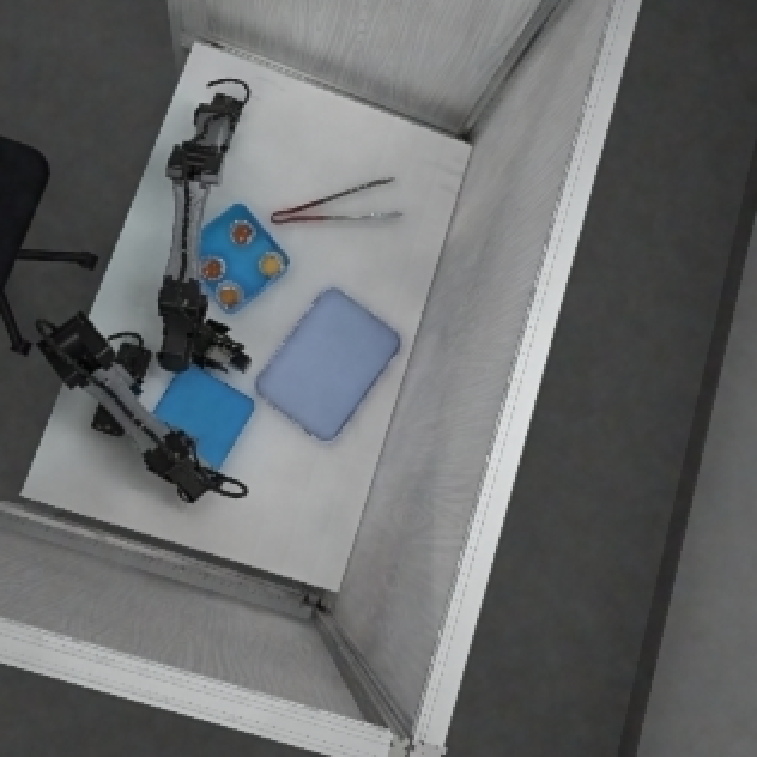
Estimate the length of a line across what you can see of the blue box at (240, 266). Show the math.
Physical size ≈ 19.3 cm
Edge pixels: (208, 225), (261, 292)
Apparent size = √((261 - 208)² + (292 - 225)²) = 85 px
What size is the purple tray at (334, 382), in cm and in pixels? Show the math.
Physical size ≈ 31.5 cm
Edge pixels: (288, 419), (370, 309)
Apparent size = √((370 - 288)² + (419 - 309)²) = 137 px
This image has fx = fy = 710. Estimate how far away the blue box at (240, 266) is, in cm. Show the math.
Distance = focal length · physical size / apparent size = 710 · 19.3 / 85 = 161.2 cm
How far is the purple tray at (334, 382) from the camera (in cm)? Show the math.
Distance = focal length · physical size / apparent size = 710 · 31.5 / 137 = 163.2 cm
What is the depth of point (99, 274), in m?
2.304
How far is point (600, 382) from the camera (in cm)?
249.7
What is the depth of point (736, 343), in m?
2.445
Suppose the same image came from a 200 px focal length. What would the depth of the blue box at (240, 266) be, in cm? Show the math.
Distance = focal length · physical size / apparent size = 200 · 19.3 / 85 = 45.4 cm
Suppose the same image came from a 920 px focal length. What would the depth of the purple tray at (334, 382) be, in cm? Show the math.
Distance = focal length · physical size / apparent size = 920 · 31.5 / 137 = 211.5 cm
